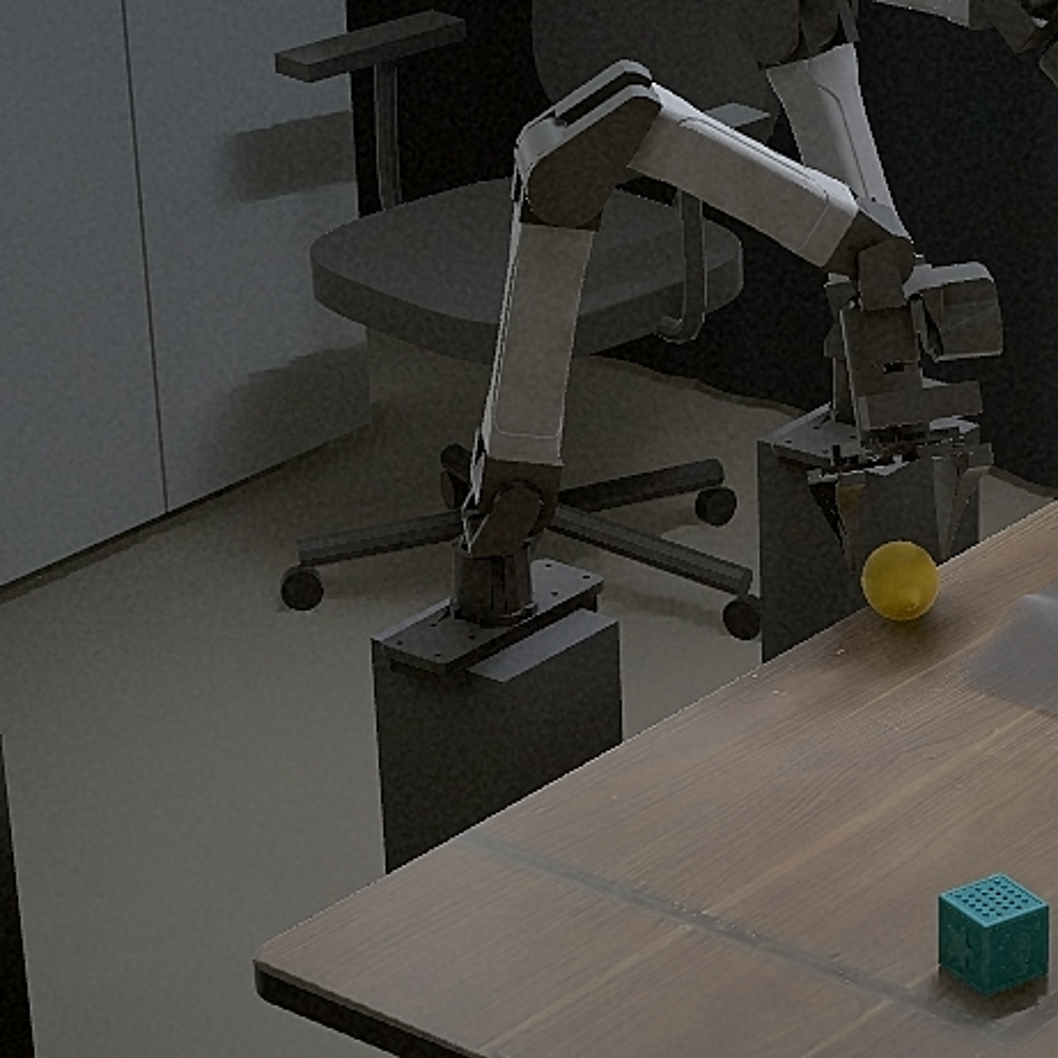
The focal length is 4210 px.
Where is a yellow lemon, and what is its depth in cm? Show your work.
Position in the image: (909, 572)
Edge pixels: (899, 541), (899, 619)
Size in the image = 619 − 541 = 78 px
True size ≈ 6.2 cm
Distance from the camera = focal length × true size / size in the image = 4210 × 6.2 / 78 = 334.6 cm
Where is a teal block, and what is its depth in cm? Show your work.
Position in the image: (999, 937)
Edge pixels: (993, 876), (993, 993)
Size in the image = 993 − 876 = 117 px
True size ≈ 8.2 cm
Distance from the camera = focal length × true size / size in the image = 4210 × 8.2 / 117 = 295.1 cm
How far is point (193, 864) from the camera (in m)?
4.847
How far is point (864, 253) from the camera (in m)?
3.228
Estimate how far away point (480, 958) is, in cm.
286.6
